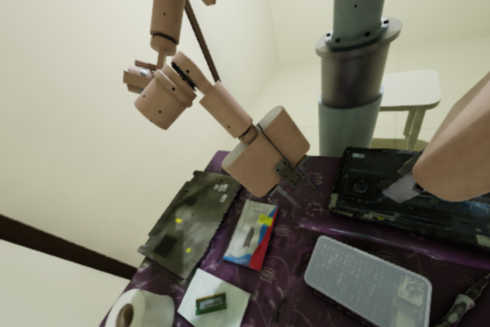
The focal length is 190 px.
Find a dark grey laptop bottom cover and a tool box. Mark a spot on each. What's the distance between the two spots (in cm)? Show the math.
Dark grey laptop bottom cover: pixel (202, 206), depth ≈ 57.5 cm
Tool box: pixel (372, 304), depth ≈ 27.7 cm
Gap across the image ≈ 32.3 cm
Depth gap = 57.5 − 27.7 = 29.8 cm
Distance = √(gap across the image² + depth gap²) = √(32.3² + 29.8²) = 43.9 cm
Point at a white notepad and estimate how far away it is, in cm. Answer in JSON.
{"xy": [220, 323], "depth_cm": 36.5}
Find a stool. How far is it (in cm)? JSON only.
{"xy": [405, 93], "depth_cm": 99.5}
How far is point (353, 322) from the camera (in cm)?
30.8
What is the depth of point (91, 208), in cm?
102.9
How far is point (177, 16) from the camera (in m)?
0.464
